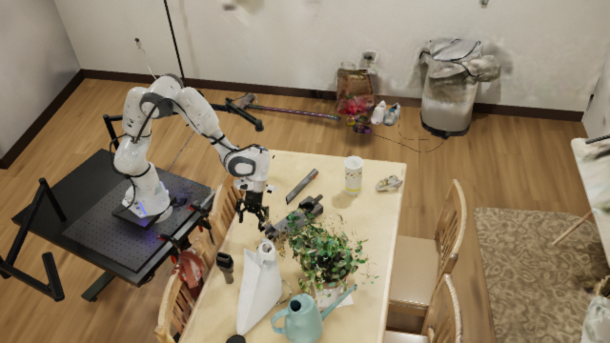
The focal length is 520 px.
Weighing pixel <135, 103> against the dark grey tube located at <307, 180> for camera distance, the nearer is pixel <135, 103>.
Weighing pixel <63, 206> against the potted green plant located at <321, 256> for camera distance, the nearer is the potted green plant located at <321, 256>.
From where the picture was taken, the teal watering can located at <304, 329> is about 1.87 meters away.
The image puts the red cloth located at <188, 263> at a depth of 2.09 meters.
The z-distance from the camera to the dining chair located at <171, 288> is 2.02 meters.
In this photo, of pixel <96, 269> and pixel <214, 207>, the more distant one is pixel <96, 269>.
